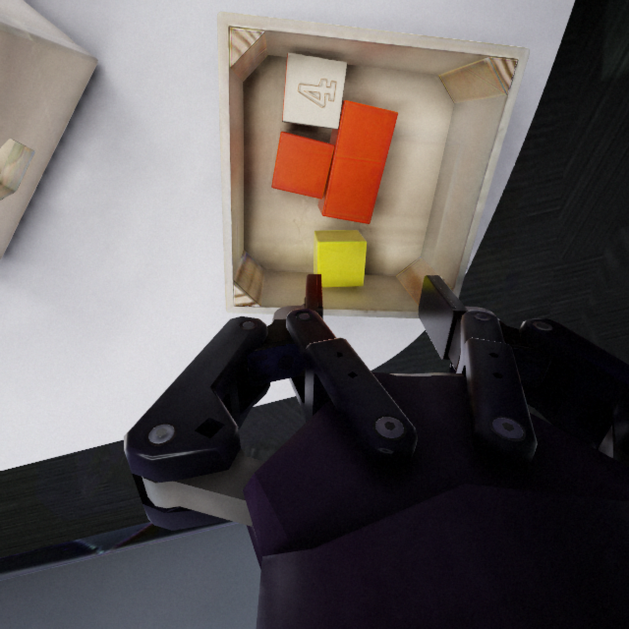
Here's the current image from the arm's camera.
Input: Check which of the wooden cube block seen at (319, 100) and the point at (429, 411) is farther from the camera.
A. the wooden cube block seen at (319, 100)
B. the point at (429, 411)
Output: A
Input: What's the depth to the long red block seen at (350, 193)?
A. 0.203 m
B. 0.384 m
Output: A
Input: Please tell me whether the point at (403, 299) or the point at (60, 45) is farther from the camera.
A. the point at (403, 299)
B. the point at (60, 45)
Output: A
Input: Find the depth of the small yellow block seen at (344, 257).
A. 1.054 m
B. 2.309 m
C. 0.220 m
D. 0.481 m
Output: C
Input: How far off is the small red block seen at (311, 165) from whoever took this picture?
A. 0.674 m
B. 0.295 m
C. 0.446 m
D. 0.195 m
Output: D
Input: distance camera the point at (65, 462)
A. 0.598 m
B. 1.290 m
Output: B
